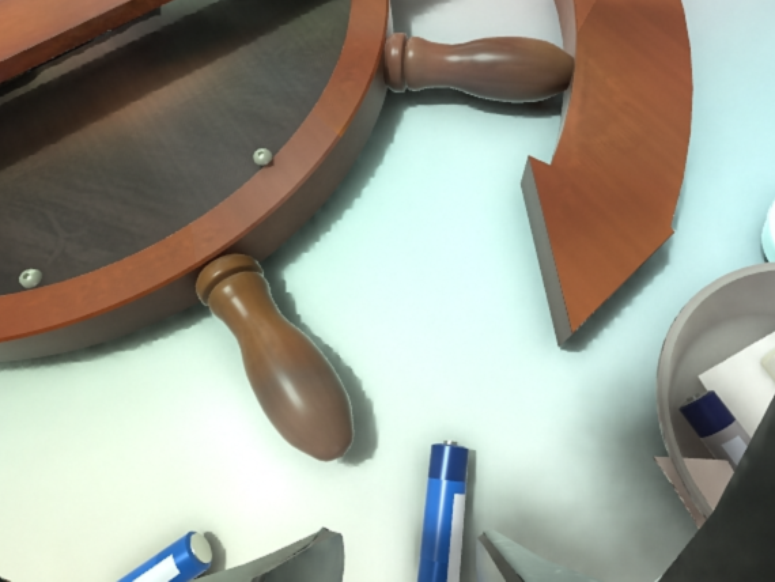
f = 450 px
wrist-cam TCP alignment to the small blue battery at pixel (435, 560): right by 0.8 centimetres / down by 4.4 centimetres
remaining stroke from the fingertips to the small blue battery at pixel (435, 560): 2.5 centimetres
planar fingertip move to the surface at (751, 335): right by 13.6 centimetres / up by 1.0 centimetres
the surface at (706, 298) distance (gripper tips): 12.9 centimetres
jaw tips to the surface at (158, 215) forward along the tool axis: 10.0 centimetres
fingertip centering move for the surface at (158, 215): left by 10.5 centimetres / up by 5.6 centimetres
